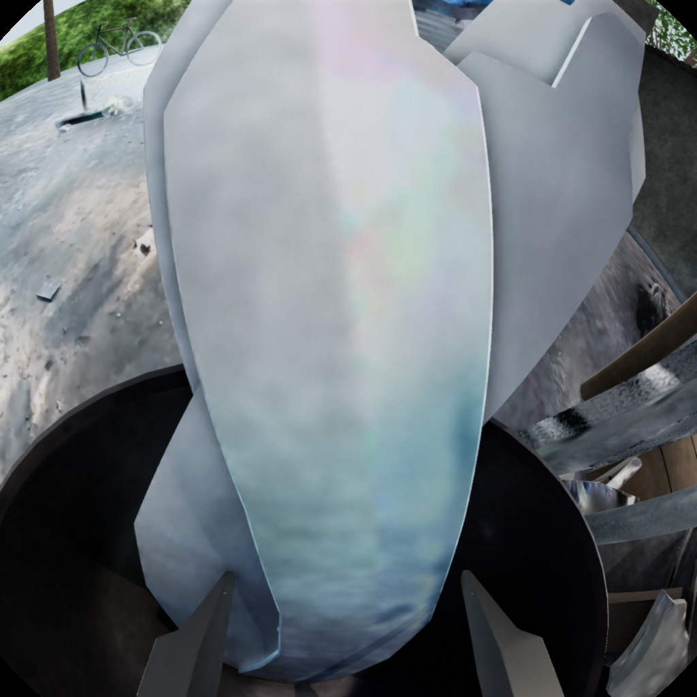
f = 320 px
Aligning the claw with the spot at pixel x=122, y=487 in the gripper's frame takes 8cm left and 2cm up.
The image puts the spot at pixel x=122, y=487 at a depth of 9cm.
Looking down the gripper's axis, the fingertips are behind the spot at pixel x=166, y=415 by 1cm.
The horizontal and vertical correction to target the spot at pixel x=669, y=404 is 18cm right and 3cm up.
